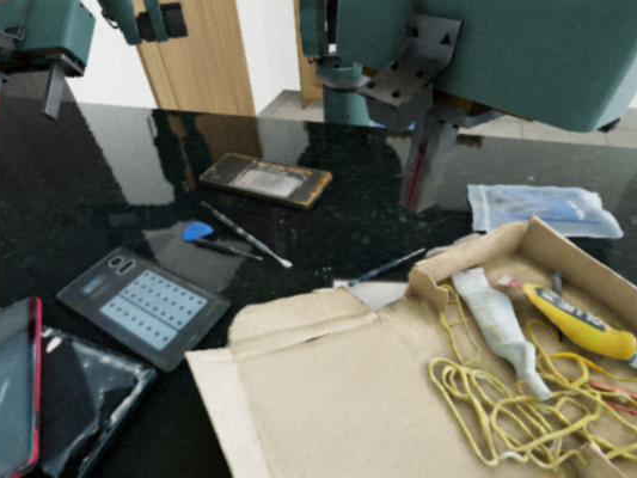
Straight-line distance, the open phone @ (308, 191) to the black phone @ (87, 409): 11 in.
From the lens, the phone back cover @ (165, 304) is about 12 in away.
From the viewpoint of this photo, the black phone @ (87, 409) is 9 in away.
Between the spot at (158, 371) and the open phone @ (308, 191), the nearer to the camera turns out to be the spot at (158, 371).
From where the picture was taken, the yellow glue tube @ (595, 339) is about 10 in away.
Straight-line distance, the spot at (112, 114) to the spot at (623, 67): 29 in.
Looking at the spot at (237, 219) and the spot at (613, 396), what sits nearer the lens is the spot at (613, 396).
